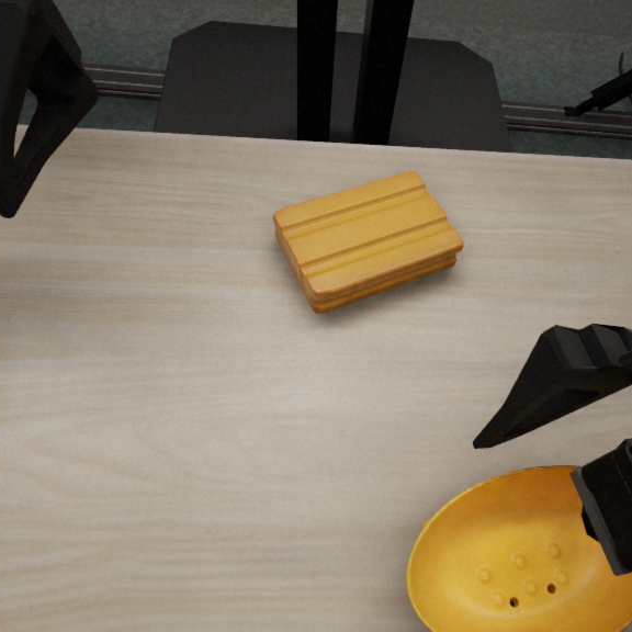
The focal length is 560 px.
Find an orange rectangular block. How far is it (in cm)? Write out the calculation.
Location: (372, 224)
Endpoints: (289, 266), (443, 210)
Apparent size = √((443 - 289)² + (266 - 210)²) = 164 px
Actual size ≈ 10.9 cm
Depth = focal length · actual size / apparent size = 560 · 10.9 / 164 = 37.2 cm
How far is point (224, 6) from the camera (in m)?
1.502
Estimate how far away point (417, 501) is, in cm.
30.6
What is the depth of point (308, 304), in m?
0.359
